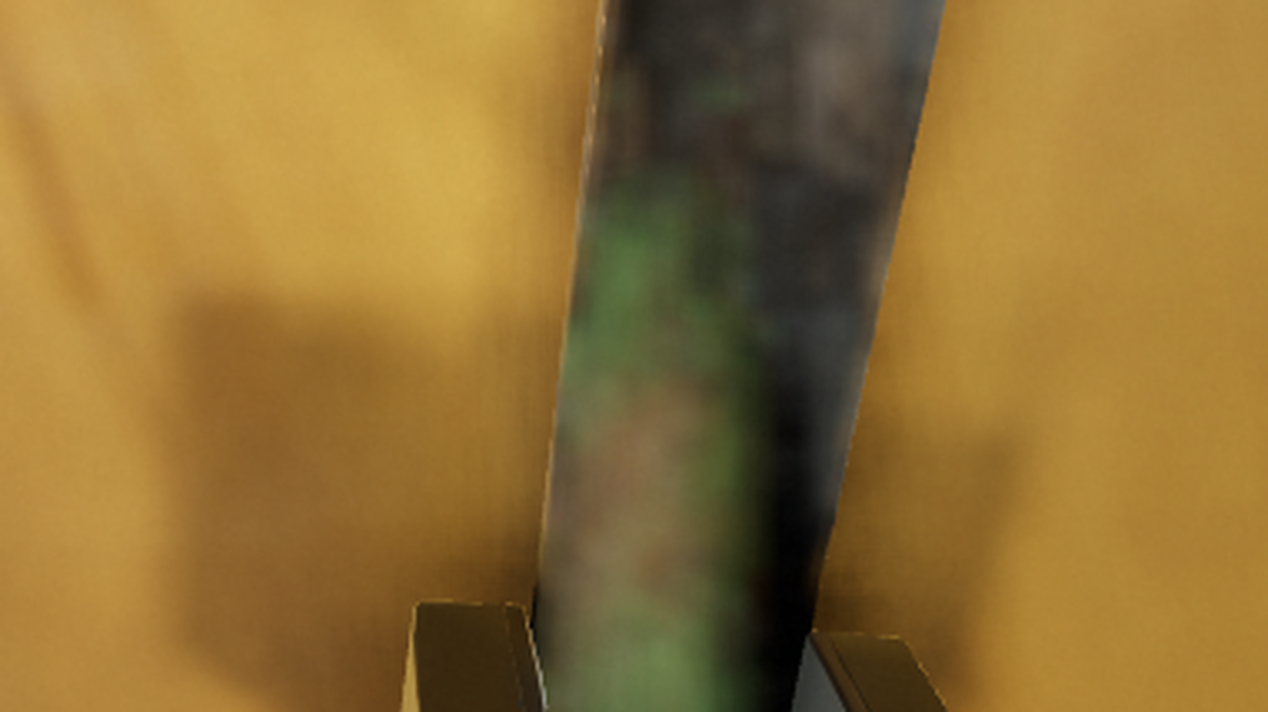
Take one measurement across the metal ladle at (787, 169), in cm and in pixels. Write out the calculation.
Real span: about 2.0 cm
Endpoints: (586, 127), (904, 194)
Span in the image = sqrt((904 - 586)^2 + (194 - 127)^2) = 325 px
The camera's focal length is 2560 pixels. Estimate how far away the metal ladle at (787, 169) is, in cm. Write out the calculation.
Depth = focal length * real span / span in the image = 2560 * 2.0 / 325 = 15.8 cm
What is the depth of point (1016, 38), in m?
0.162
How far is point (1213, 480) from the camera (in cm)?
17.3
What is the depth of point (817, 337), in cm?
15.7
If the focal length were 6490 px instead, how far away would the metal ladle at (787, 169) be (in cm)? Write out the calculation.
Depth = focal length * real span / span in the image = 6490 * 2.0 / 325 = 39.9 cm
